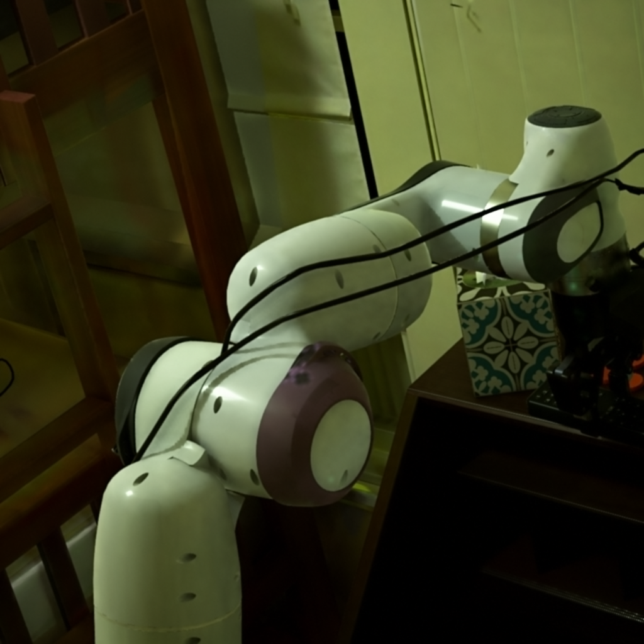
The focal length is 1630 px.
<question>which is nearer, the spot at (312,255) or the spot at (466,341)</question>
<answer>the spot at (312,255)</answer>
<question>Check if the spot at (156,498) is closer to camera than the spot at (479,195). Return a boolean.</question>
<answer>true</answer>
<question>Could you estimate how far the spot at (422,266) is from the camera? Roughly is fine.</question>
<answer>1.3 metres</answer>
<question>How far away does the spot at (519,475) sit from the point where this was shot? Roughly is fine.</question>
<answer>2.0 metres</answer>
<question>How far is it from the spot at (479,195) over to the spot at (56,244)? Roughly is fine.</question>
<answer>0.7 metres</answer>
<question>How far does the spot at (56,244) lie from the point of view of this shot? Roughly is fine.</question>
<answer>2.0 metres</answer>
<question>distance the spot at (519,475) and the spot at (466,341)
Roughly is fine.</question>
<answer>0.2 metres</answer>
